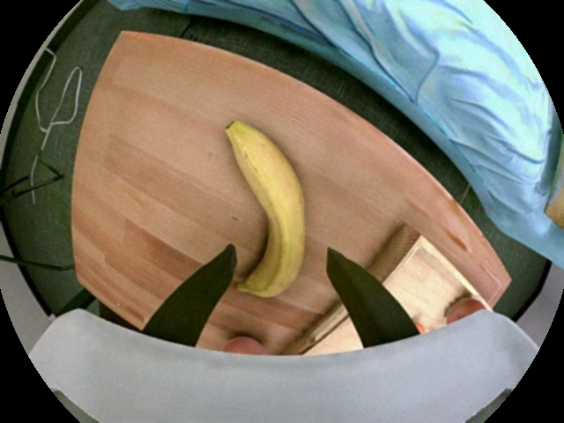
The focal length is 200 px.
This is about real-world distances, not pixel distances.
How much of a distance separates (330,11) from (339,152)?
0.959ft

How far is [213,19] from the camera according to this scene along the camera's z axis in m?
0.478

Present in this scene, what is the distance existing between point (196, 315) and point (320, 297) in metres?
0.179

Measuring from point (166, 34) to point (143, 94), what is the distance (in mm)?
730

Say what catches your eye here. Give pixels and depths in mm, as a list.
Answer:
- banana [287,239]: 158 mm

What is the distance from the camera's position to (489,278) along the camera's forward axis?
23.3 centimetres

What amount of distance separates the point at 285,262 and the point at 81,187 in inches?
11.96

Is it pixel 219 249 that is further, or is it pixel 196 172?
pixel 219 249

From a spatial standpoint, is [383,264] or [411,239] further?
[383,264]

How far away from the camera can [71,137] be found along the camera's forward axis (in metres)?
0.589

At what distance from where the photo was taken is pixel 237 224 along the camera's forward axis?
0.199 meters

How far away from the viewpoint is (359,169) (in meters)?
0.181

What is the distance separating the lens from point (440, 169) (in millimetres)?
641

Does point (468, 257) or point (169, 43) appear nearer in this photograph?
point (169, 43)

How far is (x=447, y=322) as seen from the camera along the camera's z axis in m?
0.227

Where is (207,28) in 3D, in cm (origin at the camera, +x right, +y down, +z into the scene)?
(-27.6, -67.8, 49.1)

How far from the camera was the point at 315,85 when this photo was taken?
1.870ft

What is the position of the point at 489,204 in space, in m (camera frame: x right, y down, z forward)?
(0.719, -0.026, 0.431)
